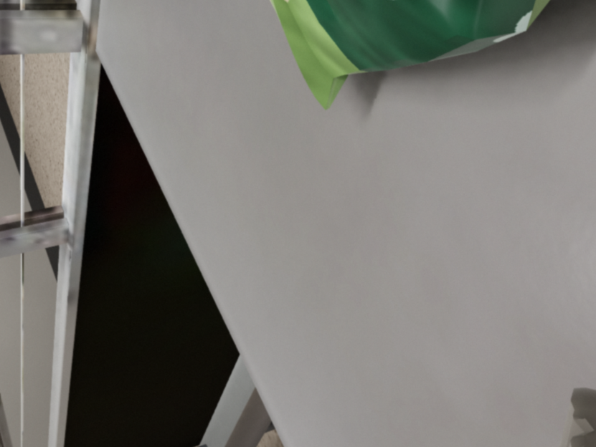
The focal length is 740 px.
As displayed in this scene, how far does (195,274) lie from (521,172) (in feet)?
3.178

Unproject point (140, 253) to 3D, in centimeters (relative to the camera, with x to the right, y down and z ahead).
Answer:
(-23.2, 4.5, 108.5)

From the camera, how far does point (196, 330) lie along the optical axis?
1.377 m

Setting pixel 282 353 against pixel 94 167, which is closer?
pixel 282 353

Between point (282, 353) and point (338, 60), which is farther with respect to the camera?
point (282, 353)

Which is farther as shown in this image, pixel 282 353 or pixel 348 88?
pixel 282 353

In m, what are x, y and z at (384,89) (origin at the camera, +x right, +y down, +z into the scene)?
(0.040, -0.062, 0.338)

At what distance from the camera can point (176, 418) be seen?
5.569ft

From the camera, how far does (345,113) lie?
36.9cm

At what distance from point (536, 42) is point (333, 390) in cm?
24.9

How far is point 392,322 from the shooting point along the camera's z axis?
370mm

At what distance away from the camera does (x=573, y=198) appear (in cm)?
25.9

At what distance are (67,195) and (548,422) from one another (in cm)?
75.5

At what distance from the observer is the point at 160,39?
0.564 m

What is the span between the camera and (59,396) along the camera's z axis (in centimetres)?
130.9

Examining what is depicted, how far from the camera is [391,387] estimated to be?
0.383 metres

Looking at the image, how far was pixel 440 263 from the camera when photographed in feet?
1.078

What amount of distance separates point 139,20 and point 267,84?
0.214 m

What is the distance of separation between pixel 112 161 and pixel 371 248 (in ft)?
1.938

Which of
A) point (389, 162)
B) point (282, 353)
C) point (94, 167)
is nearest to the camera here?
point (389, 162)

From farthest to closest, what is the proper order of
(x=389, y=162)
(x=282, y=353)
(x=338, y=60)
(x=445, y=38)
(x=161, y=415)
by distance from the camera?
(x=161, y=415), (x=282, y=353), (x=389, y=162), (x=338, y=60), (x=445, y=38)

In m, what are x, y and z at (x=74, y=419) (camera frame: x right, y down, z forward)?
(-0.436, 0.383, 1.445)

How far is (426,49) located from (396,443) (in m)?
0.227
